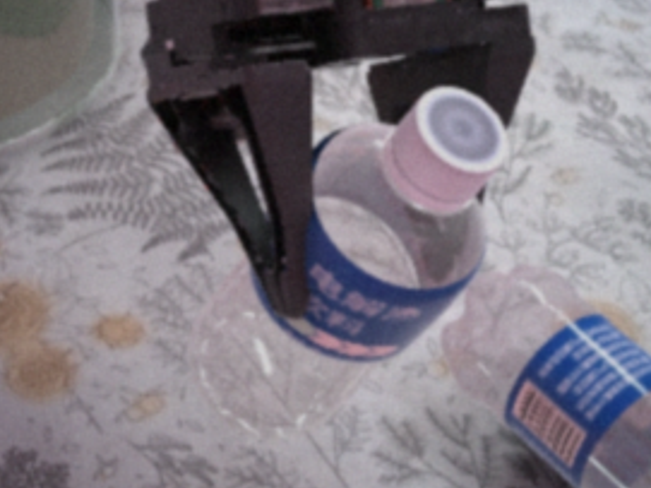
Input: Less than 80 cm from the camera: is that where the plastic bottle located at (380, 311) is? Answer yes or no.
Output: yes
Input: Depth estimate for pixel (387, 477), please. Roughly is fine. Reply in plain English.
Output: Estimated at 51 cm.
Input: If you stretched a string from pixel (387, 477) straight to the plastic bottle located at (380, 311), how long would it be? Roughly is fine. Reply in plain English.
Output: About 15 cm, straight-line.
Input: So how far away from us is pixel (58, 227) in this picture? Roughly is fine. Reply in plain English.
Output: Somewhere near 62 cm.
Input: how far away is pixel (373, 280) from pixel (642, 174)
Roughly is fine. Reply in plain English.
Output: 32 cm
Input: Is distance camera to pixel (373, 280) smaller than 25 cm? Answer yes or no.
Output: no
